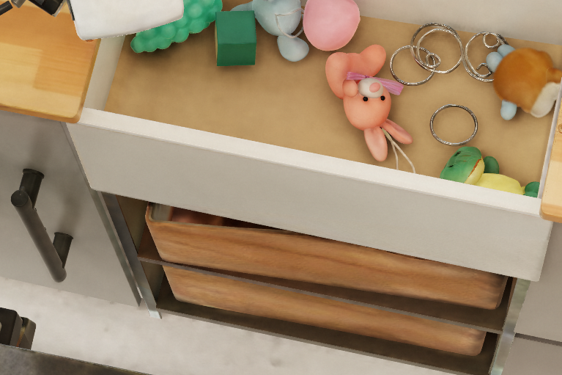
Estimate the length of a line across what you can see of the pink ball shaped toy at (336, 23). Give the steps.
Physical size ≈ 4.1 cm
Endpoints: (304, 12), (356, 30)
Size in pixels = √((356 - 304)² + (30 - 12)²) = 55 px
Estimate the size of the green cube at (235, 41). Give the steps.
Physical size ≈ 4.0 cm
Endpoints: (234, 11), (236, 65)
Size in pixels = √((236 - 234)² + (65 - 11)²) = 54 px
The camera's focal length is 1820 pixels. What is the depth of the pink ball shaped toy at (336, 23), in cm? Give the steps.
Distance from the camera = focal length × physical size / size in pixels = 1820 × 4.1 / 55 = 135.7 cm
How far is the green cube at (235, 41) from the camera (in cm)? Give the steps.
Distance from the camera = focal length × physical size / size in pixels = 1820 × 4.0 / 54 = 134.8 cm
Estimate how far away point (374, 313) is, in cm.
166.8
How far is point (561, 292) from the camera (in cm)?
141.3
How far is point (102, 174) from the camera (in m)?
1.374
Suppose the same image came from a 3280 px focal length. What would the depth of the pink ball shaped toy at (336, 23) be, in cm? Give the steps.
Distance from the camera = focal length × physical size / size in pixels = 3280 × 4.1 / 55 = 244.5 cm
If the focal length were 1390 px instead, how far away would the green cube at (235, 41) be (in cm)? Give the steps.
Distance from the camera = focal length × physical size / size in pixels = 1390 × 4.0 / 54 = 103.0 cm
